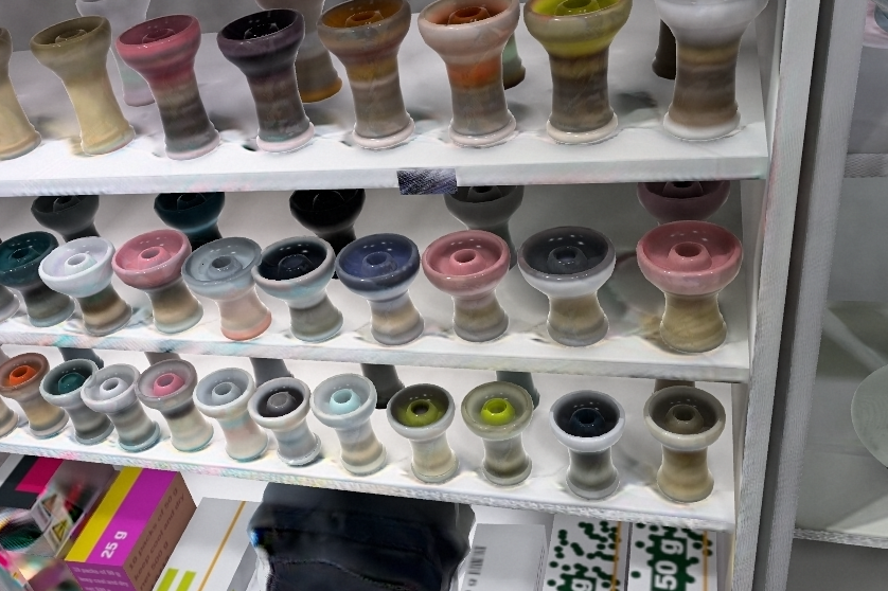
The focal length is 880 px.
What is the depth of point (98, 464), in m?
1.11
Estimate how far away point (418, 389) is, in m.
0.75
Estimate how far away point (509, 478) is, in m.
0.73
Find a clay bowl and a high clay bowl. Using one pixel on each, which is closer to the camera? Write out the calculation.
Clay bowl: pixel (23, 254), depth ~ 76.4 cm
High clay bowl: pixel (709, 81), depth ~ 49.6 cm
Depths: 49.6 < 76.4
Closer: high clay bowl
